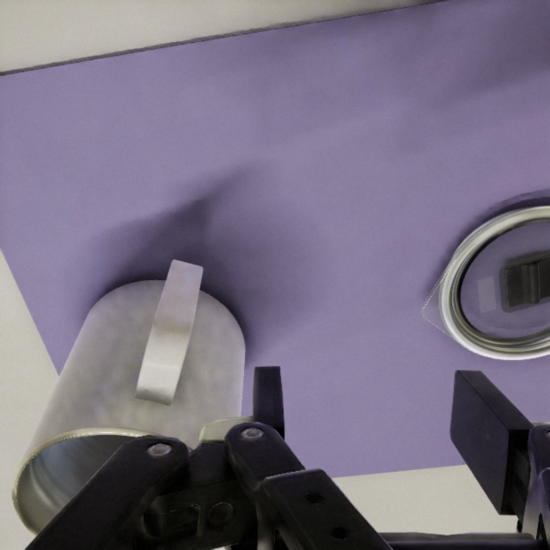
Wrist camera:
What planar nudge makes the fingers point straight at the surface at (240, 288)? Needs 39 millimetres to the left and 0 millimetres up to point at the surface at (240, 288).
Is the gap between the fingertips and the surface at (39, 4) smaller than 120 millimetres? no
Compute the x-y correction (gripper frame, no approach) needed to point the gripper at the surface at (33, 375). To line the gripper up with the surface at (33, 375) in its own frame, it should move 154 millimetres to the left and 55 millimetres down.
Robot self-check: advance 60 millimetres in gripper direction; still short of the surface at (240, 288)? yes
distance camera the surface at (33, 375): I'd estimate 326 millimetres.
